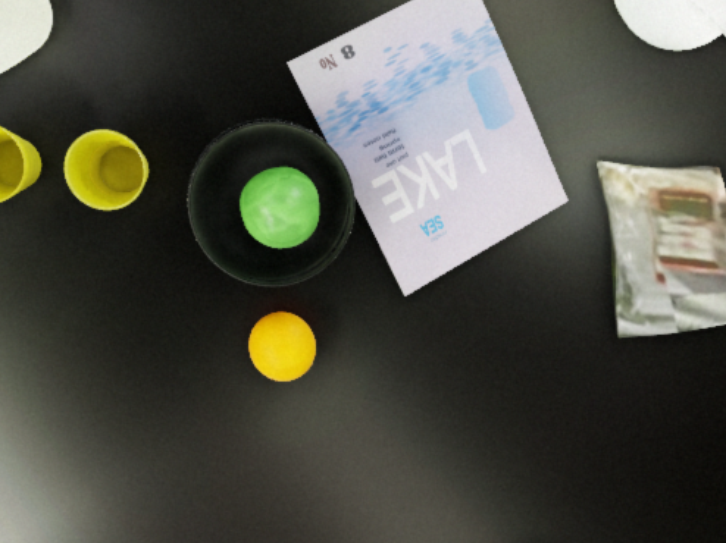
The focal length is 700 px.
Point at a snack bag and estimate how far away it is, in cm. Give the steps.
Pixel: (653, 283)
Edge pixels: (671, 167), (692, 329)
Size in the image = sqrt((692 - 671)^2 + (329 - 167)^2) = 163 px
Real size ≈ 20.0 cm
Depth = focal length * real size / size in the image = 700 * 20.0 / 163 = 85.9 cm
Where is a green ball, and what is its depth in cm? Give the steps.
Pixel: (271, 206)
Edge pixels: (279, 167), (279, 248)
Size in the image = 248 - 167 = 81 px
Real size ≈ 8.0 cm
Depth = focal length * real size / size in the image = 700 * 8.0 / 81 = 69.1 cm
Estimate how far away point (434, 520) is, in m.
0.883
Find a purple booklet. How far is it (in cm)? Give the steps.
Pixel: (454, 91)
Edge pixels: (378, 17), (492, 244)
Size in the image = sqrt((492 - 378)^2 + (244 - 17)^2) = 254 px
Real size ≈ 28.4 cm
Depth = focal length * real size / size in the image = 700 * 28.4 / 254 = 78.3 cm
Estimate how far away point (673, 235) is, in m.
0.818
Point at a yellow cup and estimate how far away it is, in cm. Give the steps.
Pixel: (90, 162)
Edge pixels: (77, 198), (132, 142)
Size in the image = sqrt((132 - 77)^2 + (198 - 142)^2) = 78 px
Real size ≈ 8.3 cm
Depth = focal length * real size / size in the image = 700 * 8.3 / 78 = 74.5 cm
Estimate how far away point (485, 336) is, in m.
0.846
